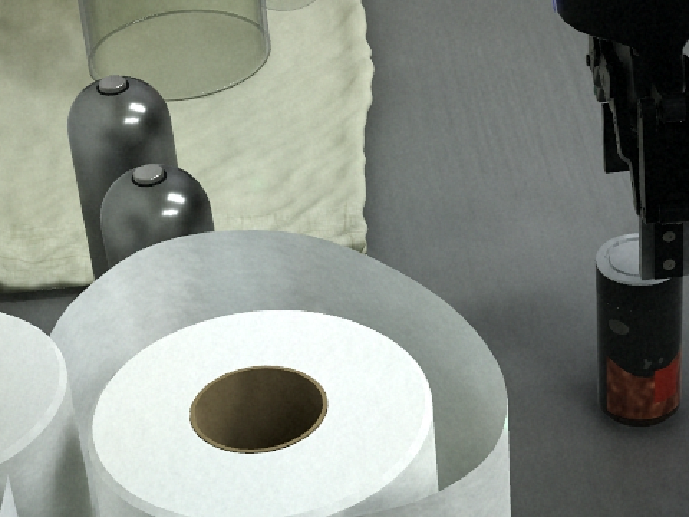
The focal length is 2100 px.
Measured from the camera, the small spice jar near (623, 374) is 100.4 centimetres away.
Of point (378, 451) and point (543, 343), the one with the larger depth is point (543, 343).
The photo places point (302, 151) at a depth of 124.4 centimetres.
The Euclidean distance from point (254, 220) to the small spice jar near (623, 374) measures 27.2 centimetres.
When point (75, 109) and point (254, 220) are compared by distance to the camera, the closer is point (75, 109).
